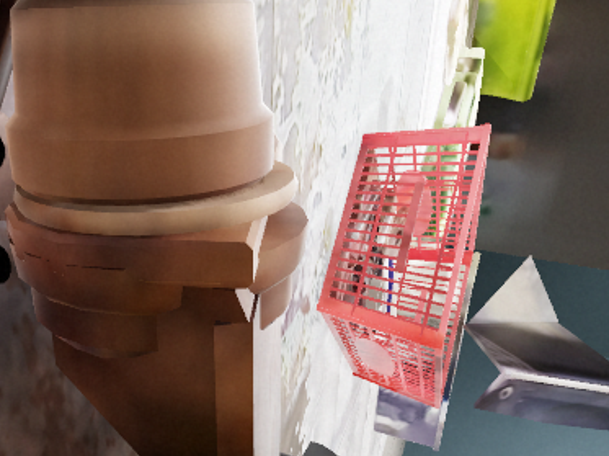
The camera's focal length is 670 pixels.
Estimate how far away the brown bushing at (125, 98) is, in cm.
7.8
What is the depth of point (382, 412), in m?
1.480
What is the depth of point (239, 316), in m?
0.075
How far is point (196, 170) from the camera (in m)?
0.075
